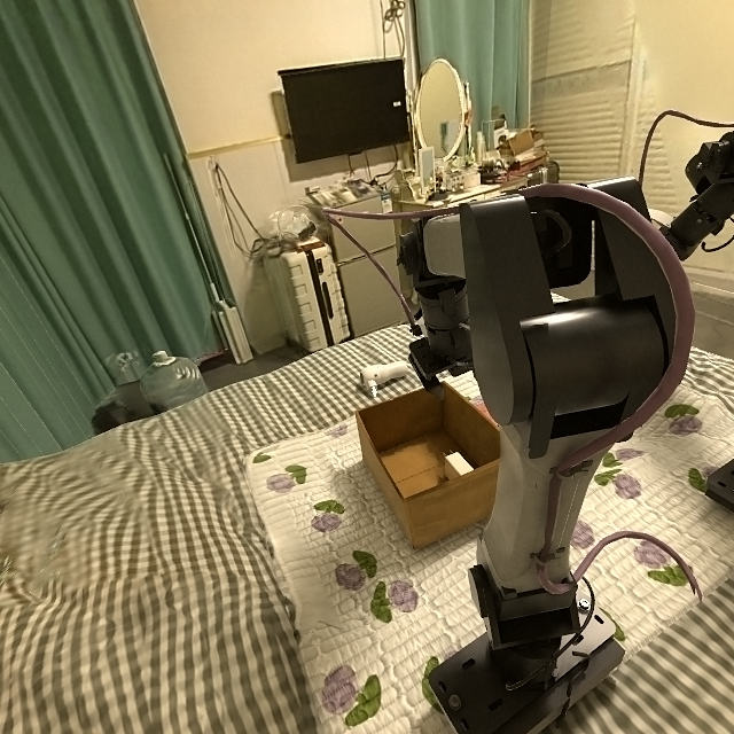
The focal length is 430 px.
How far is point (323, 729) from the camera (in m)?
0.440
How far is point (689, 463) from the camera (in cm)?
67.3
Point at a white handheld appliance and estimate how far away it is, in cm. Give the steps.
Location: (398, 367)
Edges: (365, 385), (398, 361)
Size in pixels = √((398 - 365)² + (385 - 361)²) = 41 px
True size ≈ 9.5 cm
Distance from the camera = focal length · true size / size in pixels = 430 · 9.5 / 41 = 99.6 cm
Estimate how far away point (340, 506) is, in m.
0.710
